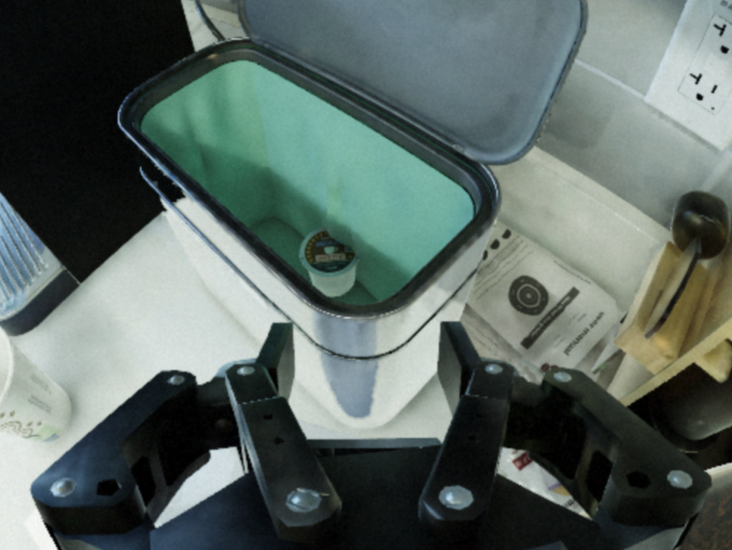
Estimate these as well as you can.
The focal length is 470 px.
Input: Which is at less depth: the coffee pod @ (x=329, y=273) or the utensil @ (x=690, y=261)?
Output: the utensil
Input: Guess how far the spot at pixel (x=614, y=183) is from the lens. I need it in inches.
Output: about 14.3 inches
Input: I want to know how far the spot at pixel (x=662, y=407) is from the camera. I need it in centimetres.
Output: about 33.3 centimetres
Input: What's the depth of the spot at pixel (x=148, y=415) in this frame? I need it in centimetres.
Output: about 9.9 centimetres
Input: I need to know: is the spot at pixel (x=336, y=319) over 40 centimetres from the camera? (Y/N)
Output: N
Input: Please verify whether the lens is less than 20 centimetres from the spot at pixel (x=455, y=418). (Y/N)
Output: Y
